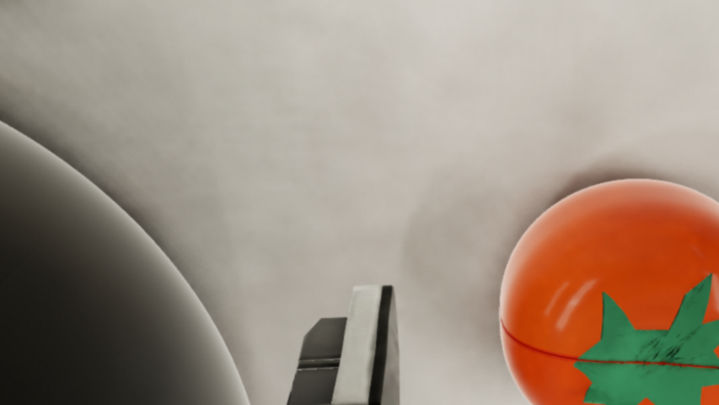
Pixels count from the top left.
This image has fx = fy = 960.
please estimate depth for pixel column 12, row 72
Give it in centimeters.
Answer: 22.4cm
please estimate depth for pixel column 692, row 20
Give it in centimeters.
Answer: 20.5cm
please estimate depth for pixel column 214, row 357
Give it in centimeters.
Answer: 21.5cm
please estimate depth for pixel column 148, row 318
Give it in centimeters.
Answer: 19.4cm
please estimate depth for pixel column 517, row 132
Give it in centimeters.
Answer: 21.8cm
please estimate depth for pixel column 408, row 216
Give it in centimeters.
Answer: 22.8cm
